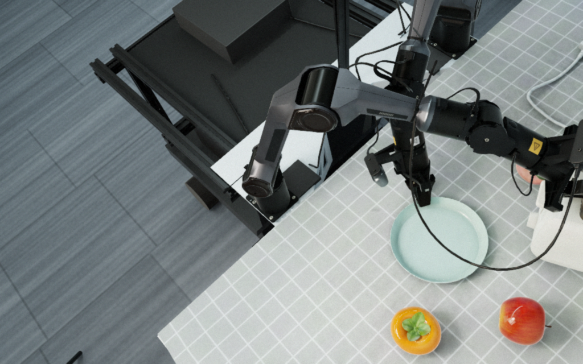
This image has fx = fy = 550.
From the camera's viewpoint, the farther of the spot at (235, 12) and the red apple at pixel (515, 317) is the spot at (235, 12).
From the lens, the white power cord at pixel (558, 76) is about 122.4 cm away.
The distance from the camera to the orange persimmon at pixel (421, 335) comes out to 93.9 cm.
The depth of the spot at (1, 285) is 212.9 cm.
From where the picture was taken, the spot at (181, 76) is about 151.8 cm away.
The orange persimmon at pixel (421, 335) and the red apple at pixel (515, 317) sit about 15.7 cm from each other.
